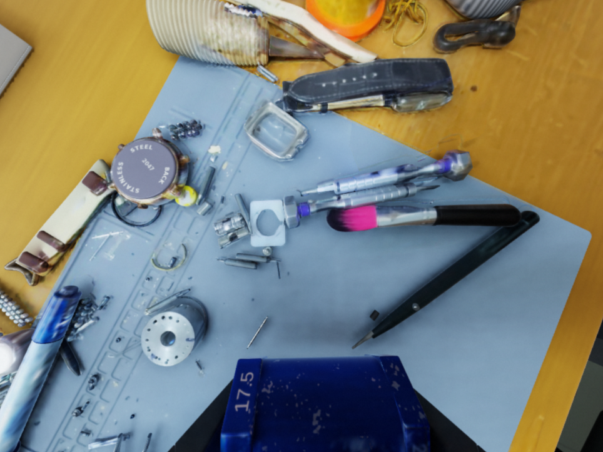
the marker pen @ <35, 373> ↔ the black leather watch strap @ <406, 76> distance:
293 mm
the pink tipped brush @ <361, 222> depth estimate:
126 mm
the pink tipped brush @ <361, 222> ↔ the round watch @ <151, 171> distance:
139 mm
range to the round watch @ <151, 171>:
118 mm
